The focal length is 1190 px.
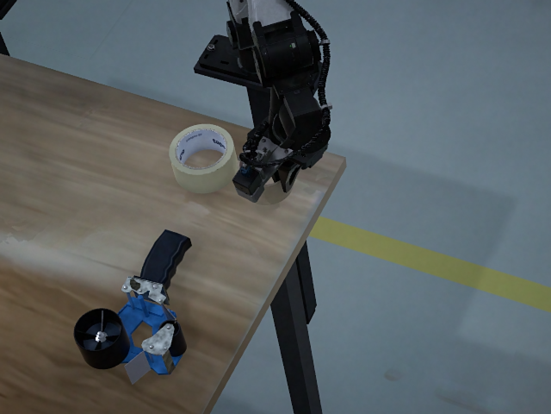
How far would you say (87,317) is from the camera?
5.445ft

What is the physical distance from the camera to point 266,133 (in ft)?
5.60

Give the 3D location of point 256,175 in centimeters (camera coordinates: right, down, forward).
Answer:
(-2.6, -4.3, 163.7)

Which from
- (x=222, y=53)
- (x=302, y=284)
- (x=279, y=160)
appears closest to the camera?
(x=279, y=160)

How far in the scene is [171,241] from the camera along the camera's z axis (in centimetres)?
172.7

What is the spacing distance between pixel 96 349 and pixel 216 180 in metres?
0.34

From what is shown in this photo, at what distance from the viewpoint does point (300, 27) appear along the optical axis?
1.57 metres

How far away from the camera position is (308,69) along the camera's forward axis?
1.61 m

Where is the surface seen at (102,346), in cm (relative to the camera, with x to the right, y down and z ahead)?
(-24.0, 19.3, 164.6)

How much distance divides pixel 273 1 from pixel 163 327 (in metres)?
0.46

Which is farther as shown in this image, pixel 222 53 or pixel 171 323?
pixel 222 53

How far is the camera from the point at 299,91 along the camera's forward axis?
5.178ft

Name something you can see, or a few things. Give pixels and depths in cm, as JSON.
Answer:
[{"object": "cream tape roll", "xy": [224, 173], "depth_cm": 181.7}]

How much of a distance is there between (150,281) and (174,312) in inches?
2.45

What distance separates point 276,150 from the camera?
5.491 ft

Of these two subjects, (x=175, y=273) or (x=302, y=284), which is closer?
(x=175, y=273)

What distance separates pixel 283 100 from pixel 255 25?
0.357 feet

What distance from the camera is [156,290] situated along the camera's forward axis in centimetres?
166.3
